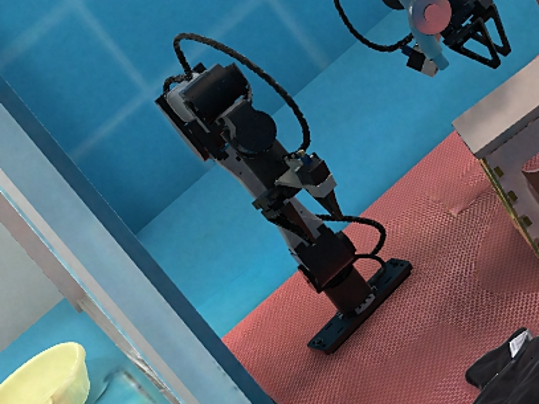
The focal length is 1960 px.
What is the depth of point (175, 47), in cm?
275.9
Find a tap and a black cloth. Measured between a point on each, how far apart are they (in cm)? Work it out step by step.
Tap: pixel (425, 20), depth ≈ 216.6 cm
Black cloth: pixel (529, 392), depth ≈ 252.9 cm
Gap in the image plane ≈ 49.8 cm
Depth gap = 252.9 - 216.6 = 36.3 cm
Distance = √(gap in the image plane² + depth gap²) = √(49.8² + 36.3²) = 61.6 cm
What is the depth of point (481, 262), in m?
2.970
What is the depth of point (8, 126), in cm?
232.6
